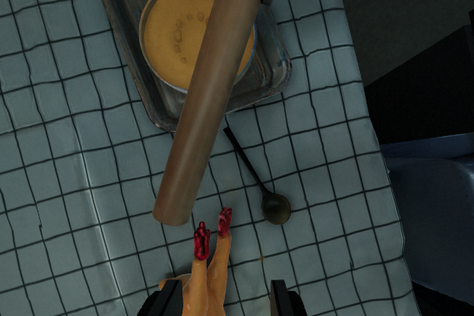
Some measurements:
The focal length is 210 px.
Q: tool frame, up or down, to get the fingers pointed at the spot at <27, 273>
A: Down
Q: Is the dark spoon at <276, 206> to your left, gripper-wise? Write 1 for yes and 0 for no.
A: 0
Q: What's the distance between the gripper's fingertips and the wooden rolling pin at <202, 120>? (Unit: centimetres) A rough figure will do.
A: About 10 centimetres
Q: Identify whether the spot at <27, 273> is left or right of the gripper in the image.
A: Left
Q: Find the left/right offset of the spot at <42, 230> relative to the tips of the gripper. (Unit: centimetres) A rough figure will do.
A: Left 24 centimetres
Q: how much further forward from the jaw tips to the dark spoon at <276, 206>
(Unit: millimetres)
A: About 160 millimetres
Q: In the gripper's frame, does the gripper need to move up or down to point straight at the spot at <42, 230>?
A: Down
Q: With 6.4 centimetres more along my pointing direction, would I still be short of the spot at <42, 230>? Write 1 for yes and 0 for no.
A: 1
